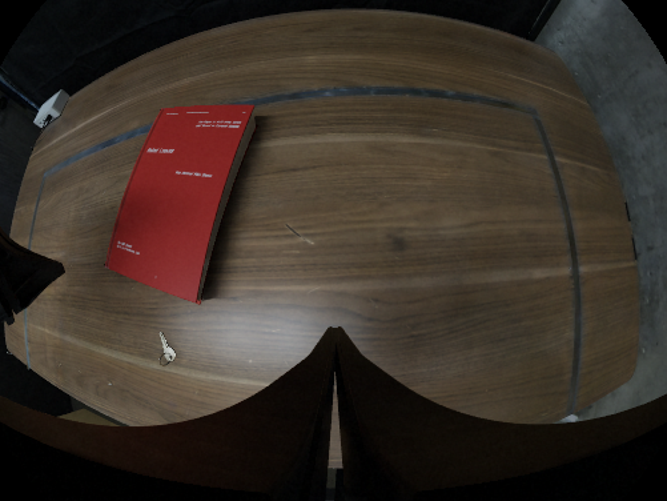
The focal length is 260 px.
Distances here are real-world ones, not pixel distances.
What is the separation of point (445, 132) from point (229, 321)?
1.148 ft

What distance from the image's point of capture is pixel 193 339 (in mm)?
265

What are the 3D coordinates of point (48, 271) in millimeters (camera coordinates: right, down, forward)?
(-321, 23, 169)

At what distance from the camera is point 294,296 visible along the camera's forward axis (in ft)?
0.88

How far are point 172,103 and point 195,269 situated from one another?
0.31 m

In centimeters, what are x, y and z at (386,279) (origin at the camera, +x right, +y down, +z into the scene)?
(5.5, 3.0, 26.9)

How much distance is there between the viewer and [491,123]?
0.30m

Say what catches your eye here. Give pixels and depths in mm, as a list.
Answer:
- notebook (188, 139): 268 mm

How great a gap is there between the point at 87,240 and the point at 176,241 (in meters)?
0.24

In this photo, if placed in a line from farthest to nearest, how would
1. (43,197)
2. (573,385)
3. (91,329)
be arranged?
(43,197) → (91,329) → (573,385)

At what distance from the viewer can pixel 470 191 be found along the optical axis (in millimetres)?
282

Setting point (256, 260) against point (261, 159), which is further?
point (261, 159)

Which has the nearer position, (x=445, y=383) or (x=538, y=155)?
(x=445, y=383)

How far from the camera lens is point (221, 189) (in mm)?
252

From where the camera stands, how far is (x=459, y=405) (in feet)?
0.78

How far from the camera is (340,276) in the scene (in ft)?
0.89

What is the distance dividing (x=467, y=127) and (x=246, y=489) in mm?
390

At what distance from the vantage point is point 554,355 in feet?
0.79
